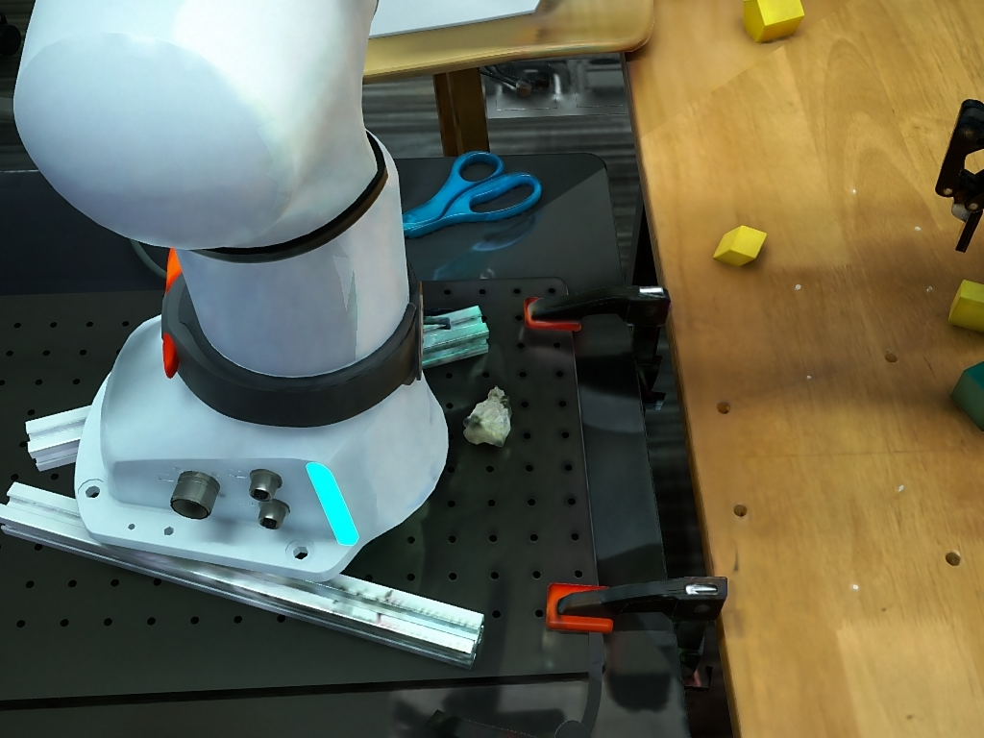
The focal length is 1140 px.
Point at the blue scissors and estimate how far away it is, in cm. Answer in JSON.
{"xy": [461, 191], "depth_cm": 91.0}
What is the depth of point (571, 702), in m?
0.662
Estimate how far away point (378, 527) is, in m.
0.661
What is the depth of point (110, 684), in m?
0.653
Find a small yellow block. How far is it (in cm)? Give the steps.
Position in the image: (748, 247)
Endpoints: (730, 265), (749, 227)
Apparent size = sqrt((749 - 730)^2 + (265 - 227)^2) = 42 px
Physical size ≈ 3.2 cm
Depth = focal length * physical size / apparent size = 1140 * 3.2 / 42 = 86.9 cm
